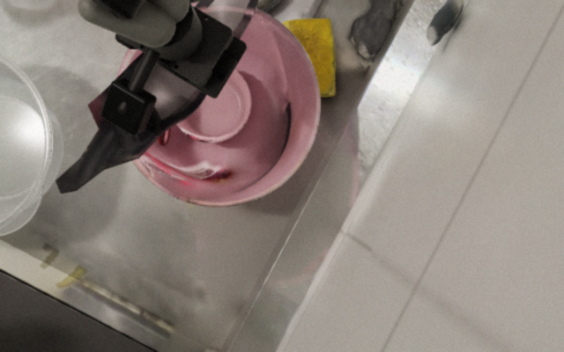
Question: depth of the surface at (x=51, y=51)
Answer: Maybe 79.3 centimeters.

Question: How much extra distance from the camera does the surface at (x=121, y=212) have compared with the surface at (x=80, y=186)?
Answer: The surface at (x=121, y=212) sits 28.8 centimeters further back.

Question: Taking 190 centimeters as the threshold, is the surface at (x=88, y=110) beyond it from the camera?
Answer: No

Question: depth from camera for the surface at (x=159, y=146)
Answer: The surface at (x=159, y=146) sits about 75.2 centimeters away.

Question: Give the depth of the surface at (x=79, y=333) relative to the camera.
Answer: The camera is 78.4 centimeters from the surface at (x=79, y=333).

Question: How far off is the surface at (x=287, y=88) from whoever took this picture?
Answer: It's about 77.6 centimeters away.

